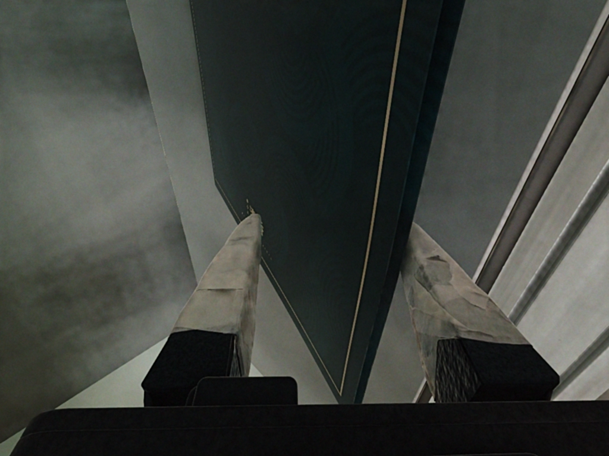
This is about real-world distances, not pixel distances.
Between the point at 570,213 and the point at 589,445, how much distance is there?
0.516 feet

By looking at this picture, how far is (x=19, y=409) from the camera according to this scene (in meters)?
0.519

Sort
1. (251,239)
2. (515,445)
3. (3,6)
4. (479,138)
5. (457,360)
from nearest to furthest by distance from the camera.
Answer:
(515,445)
(457,360)
(251,239)
(479,138)
(3,6)

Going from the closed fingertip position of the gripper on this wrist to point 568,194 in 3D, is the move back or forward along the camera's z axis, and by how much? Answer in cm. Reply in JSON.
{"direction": "forward", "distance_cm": 3.8}

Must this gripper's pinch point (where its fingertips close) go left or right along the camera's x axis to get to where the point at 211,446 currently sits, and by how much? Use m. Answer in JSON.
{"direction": "left", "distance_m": 0.023}

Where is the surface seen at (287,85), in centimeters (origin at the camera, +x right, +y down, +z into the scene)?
(-0.8, -6.7, 14.7)

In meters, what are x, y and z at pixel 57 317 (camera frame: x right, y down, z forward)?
(-0.392, 0.143, 0.499)

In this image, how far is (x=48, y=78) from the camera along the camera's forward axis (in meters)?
0.368

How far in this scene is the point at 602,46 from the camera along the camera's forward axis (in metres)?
0.138

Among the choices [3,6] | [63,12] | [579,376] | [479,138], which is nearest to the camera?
[479,138]

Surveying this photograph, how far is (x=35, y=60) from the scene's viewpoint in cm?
35.4

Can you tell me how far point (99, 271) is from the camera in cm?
51.3

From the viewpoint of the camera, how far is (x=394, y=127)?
8.7 centimetres

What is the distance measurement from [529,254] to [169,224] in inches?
21.26

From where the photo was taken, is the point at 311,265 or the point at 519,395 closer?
the point at 519,395

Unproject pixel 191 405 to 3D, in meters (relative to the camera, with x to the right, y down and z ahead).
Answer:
(-0.019, 0.030, 0.053)

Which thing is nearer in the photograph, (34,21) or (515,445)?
(515,445)

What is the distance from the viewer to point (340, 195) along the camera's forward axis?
127 millimetres

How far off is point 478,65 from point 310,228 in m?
0.118

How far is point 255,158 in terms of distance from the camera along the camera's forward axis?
230 millimetres

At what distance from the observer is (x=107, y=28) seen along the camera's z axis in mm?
387

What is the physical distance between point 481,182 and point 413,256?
0.355ft

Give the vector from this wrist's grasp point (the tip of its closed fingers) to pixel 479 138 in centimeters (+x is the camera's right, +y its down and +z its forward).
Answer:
(8.6, -5.2, 4.6)

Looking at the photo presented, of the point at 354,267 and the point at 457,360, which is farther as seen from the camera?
the point at 354,267

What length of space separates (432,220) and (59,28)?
0.451m

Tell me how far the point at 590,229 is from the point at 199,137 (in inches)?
15.23

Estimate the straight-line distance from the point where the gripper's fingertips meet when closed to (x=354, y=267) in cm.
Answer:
2.0
